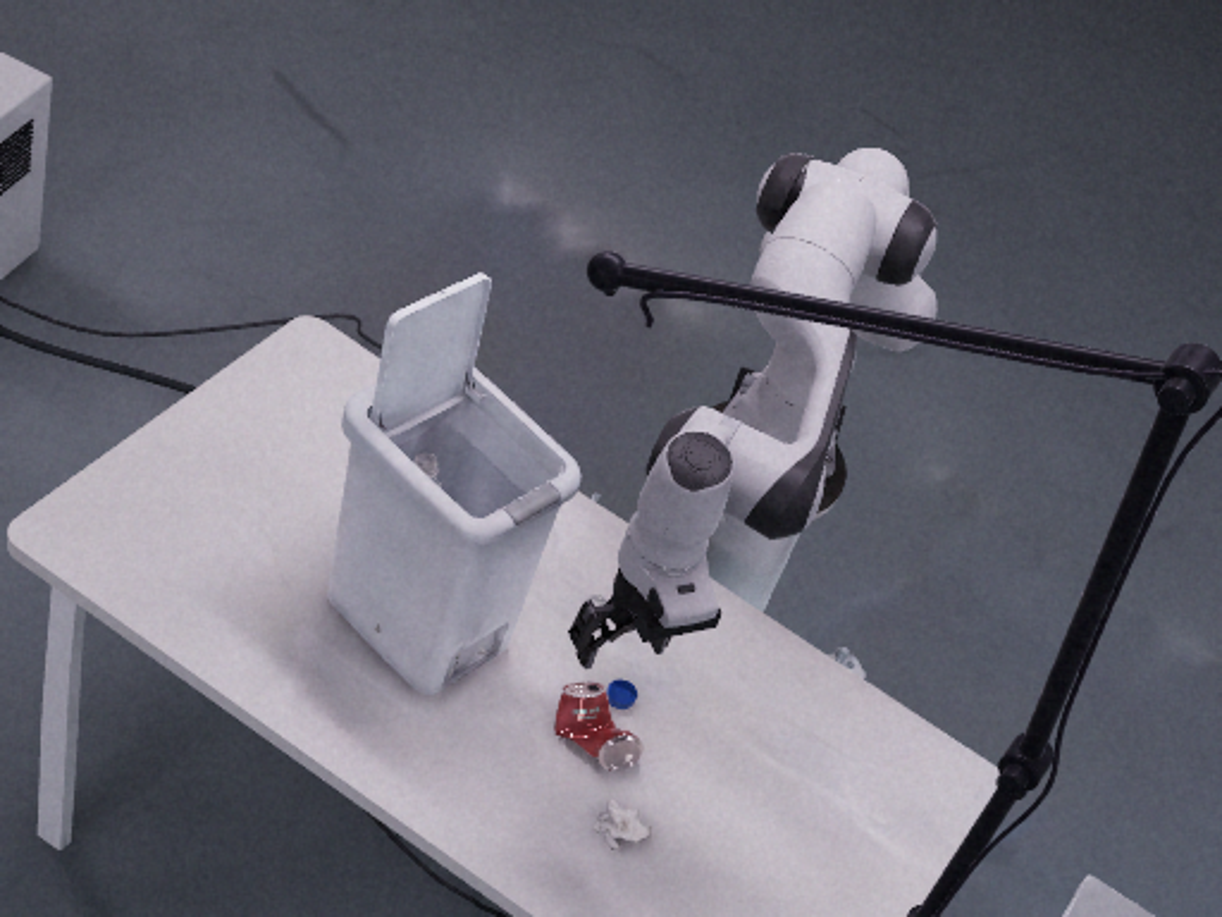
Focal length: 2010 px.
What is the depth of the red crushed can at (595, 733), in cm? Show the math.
Real size ≈ 12.7 cm
Opposite edges: (563, 686), (621, 770)
Size in the image = √((621 - 563)² + (770 - 686)²) = 102 px
Depth = focal length × real size / size in the image = 2010 × 12.7 / 102 = 250.3 cm
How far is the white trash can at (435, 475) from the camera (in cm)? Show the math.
Real size ≈ 26.3 cm
Opposite edges: (346, 435), (550, 528)
Size in the image = √((550 - 346)² + (528 - 435)²) = 224 px
Depth = focal length × real size / size in the image = 2010 × 26.3 / 224 = 236.0 cm
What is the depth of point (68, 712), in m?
2.81
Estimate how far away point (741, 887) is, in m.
2.41
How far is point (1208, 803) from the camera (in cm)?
369.6
